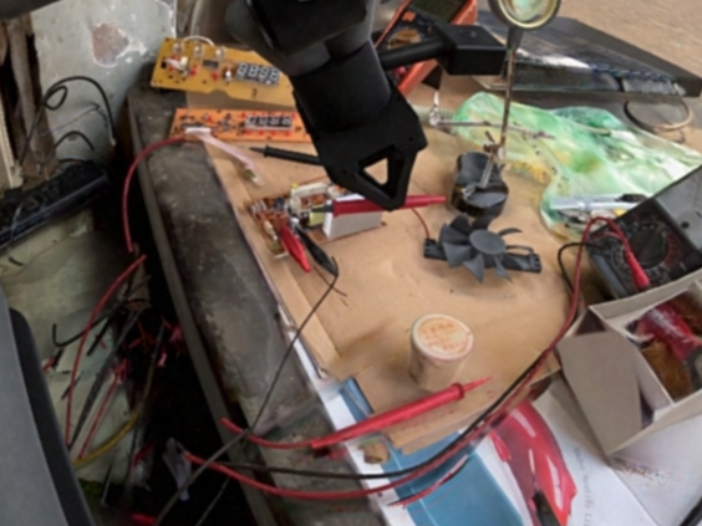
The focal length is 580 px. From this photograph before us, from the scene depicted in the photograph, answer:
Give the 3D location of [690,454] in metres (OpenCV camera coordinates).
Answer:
(0.261, 0.157, 0.380)

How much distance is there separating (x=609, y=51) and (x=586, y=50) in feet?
0.211

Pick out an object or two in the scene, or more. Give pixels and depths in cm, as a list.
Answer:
- black flat rectangular slab [571, 54]: 81.2 cm
- white cardboard parts box [645, 392]: 33.3 cm
- black power strip [14, 224]: 61.0 cm

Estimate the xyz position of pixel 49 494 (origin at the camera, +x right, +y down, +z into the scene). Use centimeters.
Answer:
(-17.5, 13.4, 28.3)

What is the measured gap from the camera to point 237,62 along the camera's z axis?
2.170ft

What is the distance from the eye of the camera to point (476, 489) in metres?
0.355

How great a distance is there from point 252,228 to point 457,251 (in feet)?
0.604

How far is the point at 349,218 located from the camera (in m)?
0.504

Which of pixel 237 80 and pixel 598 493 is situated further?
pixel 237 80

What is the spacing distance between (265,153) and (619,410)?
41.9cm

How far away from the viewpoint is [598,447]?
384 mm

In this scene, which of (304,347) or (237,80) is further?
(237,80)

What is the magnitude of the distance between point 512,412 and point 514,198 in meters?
0.274

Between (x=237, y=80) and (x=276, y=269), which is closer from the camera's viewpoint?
(x=276, y=269)

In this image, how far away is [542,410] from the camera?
40.6 centimetres

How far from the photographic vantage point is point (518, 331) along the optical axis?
1.502ft

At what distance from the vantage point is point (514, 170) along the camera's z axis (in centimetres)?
63.9

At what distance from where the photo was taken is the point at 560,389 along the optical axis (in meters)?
0.421
